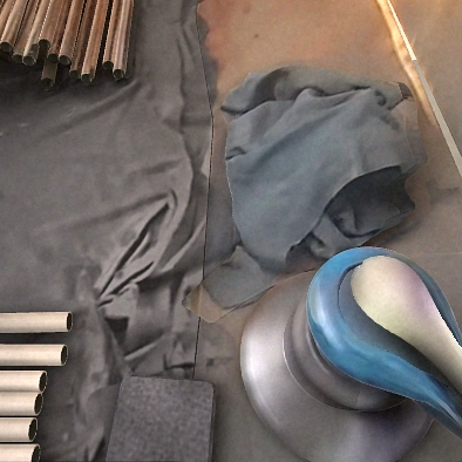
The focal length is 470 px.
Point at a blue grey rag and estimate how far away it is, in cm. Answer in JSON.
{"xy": [312, 154], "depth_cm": 35.8}
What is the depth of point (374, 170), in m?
0.342
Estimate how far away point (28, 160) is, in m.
0.419
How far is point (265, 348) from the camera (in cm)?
29.4
